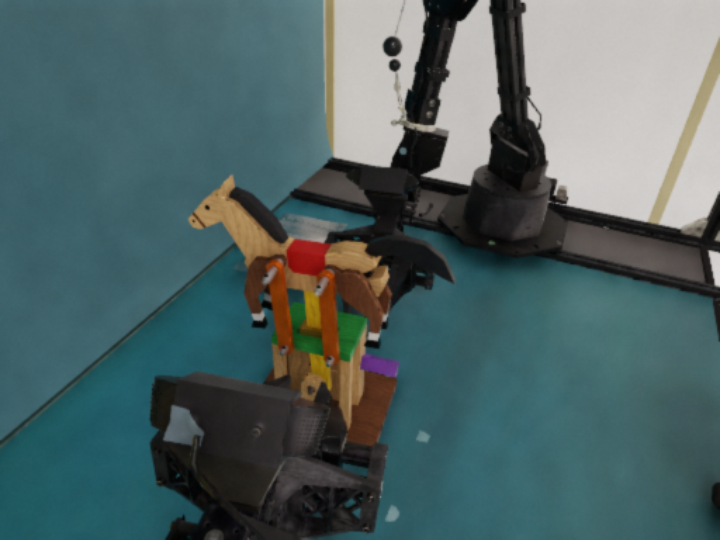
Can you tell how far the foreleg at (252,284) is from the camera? The camera is 49.7 centimetres from the foreleg at (252,284).
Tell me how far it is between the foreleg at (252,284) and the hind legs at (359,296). About 10.3 centimetres apart.
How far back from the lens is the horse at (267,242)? Roughly 47.3 centimetres from the viewpoint.
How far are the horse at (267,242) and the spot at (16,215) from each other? It's about 26.4 centimetres.
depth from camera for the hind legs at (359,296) Roughly 46.7 centimetres from the viewpoint.
